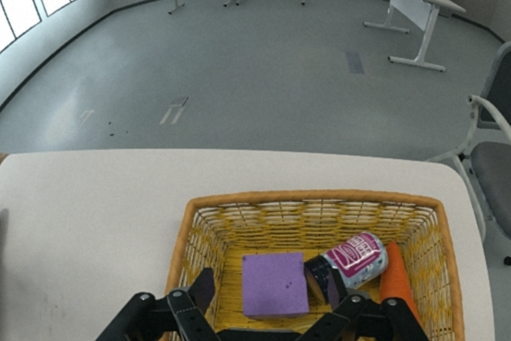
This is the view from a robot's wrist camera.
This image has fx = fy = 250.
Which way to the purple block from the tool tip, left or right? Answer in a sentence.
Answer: The lateral correction needed for the purple block is to the left.
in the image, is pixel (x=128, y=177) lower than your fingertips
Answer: No.
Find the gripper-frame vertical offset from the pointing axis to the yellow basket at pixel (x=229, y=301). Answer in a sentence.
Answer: In the gripper's frame, the yellow basket at pixel (x=229, y=301) sits relative to its pointing line, up or down, at 8 cm down.
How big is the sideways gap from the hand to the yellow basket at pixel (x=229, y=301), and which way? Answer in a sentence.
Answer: The lateral offset of the yellow basket at pixel (x=229, y=301) from the gripper fingertips is 5 cm left.
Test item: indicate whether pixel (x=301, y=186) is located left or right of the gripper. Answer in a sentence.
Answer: To grasp pixel (x=301, y=186), the jaws have to slide right.
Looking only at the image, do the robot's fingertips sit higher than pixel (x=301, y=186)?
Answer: No.
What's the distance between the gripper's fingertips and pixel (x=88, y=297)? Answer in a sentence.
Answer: The Euclidean distance from the gripper fingertips to pixel (x=88, y=297) is 29 cm.
